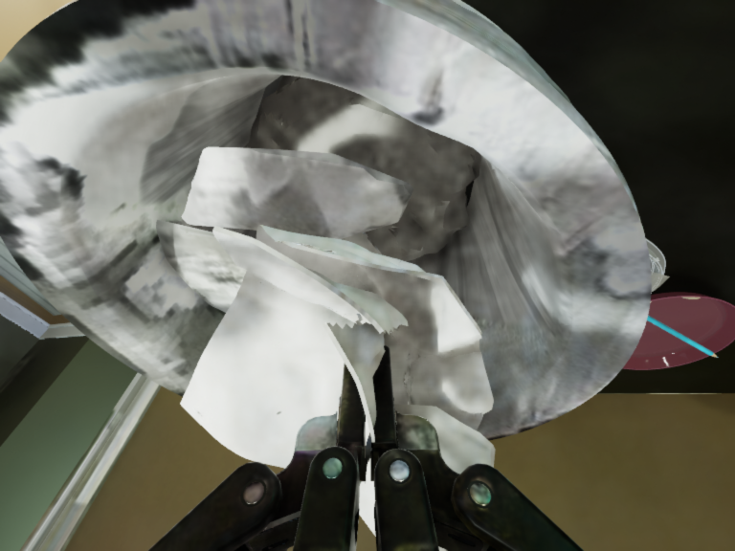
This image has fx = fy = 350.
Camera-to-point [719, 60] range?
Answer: 29.1 centimetres
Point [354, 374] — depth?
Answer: 8.2 centimetres
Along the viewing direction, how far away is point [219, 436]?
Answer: 16.3 centimetres
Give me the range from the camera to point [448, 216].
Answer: 27.1 centimetres
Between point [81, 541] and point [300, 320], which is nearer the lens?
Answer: Point [300, 320]
